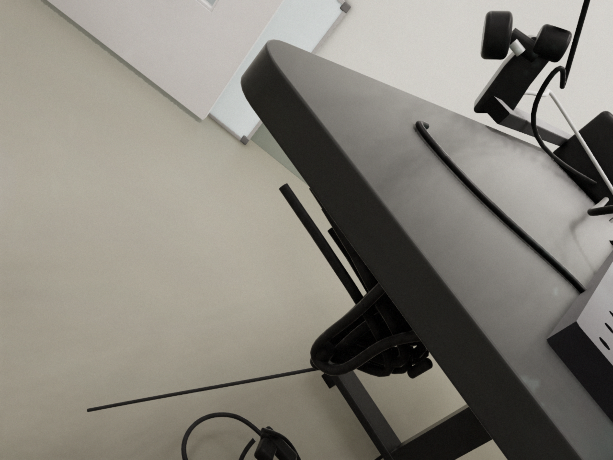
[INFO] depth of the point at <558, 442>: 6 inches
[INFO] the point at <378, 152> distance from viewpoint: 8 inches
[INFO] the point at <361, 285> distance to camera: 69 inches
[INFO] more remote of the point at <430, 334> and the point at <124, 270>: The point at <124, 270>
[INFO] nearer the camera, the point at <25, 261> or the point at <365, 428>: The point at <25, 261>
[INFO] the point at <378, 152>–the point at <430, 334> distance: 3 inches
